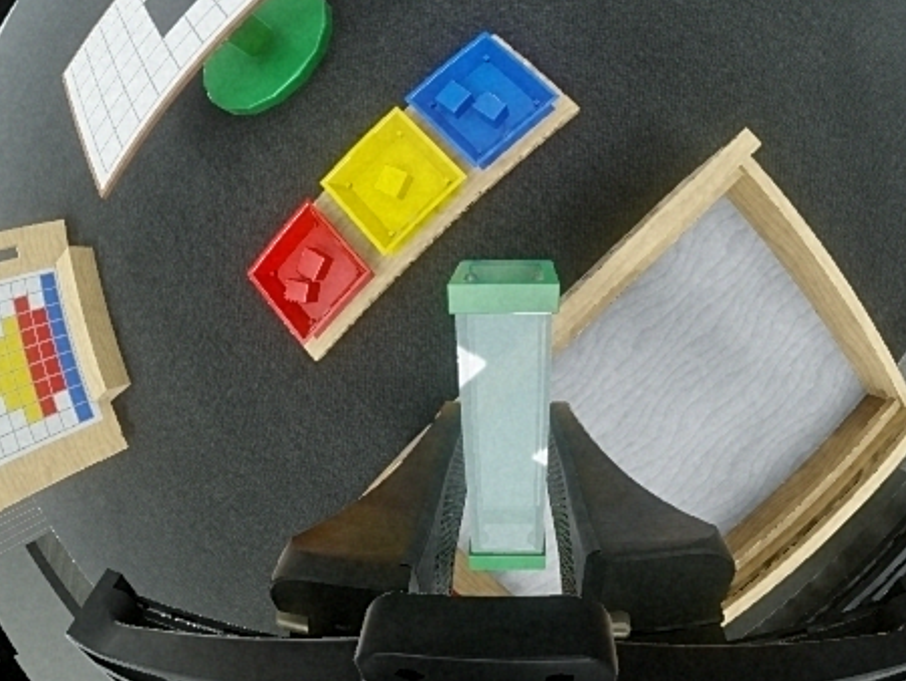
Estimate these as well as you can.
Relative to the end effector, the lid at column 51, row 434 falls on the left.
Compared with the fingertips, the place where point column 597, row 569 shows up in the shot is lower.
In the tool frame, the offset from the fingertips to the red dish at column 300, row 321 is 12.1 cm to the left, 1.4 cm down and 11.8 cm forward.
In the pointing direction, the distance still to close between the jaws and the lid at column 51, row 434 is 6.1 cm.
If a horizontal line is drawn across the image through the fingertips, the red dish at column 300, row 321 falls above it.
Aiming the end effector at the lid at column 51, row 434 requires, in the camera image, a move down.
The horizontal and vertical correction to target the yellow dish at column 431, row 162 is 4.3 cm to the left and 6.8 cm up.
